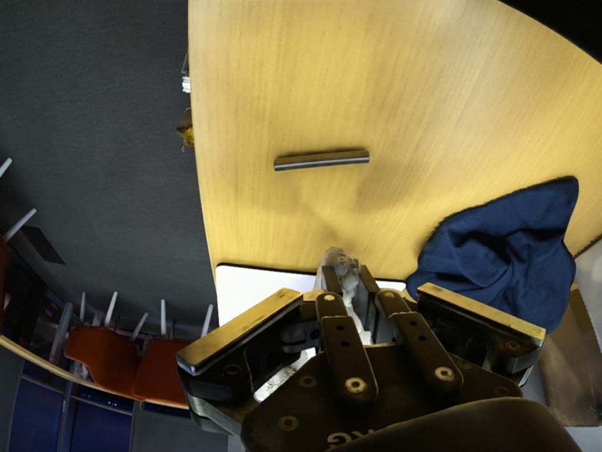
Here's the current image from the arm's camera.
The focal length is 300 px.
### What depth does the camera see the long steel pin at (345, 160) at? Report lengths in centimetres.
17.5

### How do point (205, 146) and point (216, 382) compare, which is closer to the camera?
point (216, 382)

### Depth estimate for point (9, 171), please. Report lengths in centimetres.
102.1

### Depth reading at point (59, 27)? Report lengths in centimetres.
59.4

### Distance, the long steel pin at (345, 160) to point (161, 382)? Report lengths in centimetres.
193.3

### Which one is farther, camera-wise: point (179, 139) or point (62, 199)?
point (62, 199)

